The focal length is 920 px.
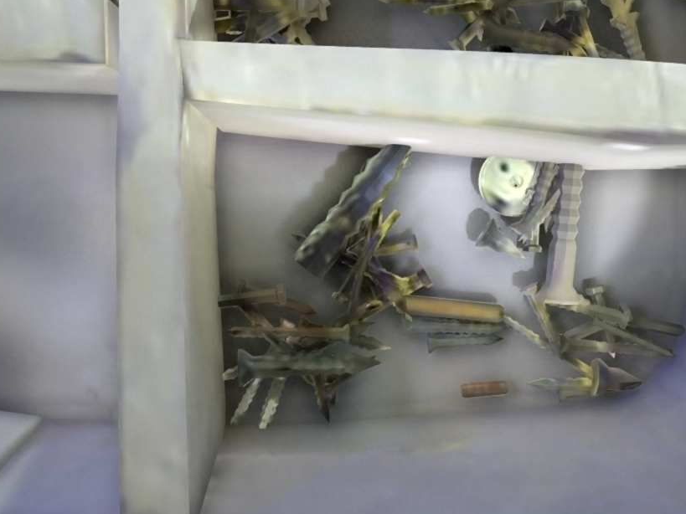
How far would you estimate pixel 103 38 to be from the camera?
0.193 m

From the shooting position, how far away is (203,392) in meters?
0.209

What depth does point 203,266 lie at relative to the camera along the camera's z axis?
0.216 metres

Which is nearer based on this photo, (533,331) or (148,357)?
(148,357)

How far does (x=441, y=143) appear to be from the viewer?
22.1cm

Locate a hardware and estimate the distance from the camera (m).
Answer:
[600,319], 0.236 m

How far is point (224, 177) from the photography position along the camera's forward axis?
24.0 centimetres

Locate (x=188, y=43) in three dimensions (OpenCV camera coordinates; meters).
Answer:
(-0.031, -0.043, 0.187)

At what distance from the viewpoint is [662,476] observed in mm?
202

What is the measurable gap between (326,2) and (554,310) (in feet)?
0.324

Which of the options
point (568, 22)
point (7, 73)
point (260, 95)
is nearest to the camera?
point (260, 95)

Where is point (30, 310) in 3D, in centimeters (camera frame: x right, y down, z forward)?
(-8.2, 1.4, 24.2)

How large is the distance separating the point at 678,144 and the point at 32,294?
163 mm

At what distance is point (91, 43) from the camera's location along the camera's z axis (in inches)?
7.61

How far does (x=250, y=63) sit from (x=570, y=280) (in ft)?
0.329

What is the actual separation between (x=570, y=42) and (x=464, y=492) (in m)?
0.115

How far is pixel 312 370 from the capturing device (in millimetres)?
233

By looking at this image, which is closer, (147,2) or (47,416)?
(147,2)
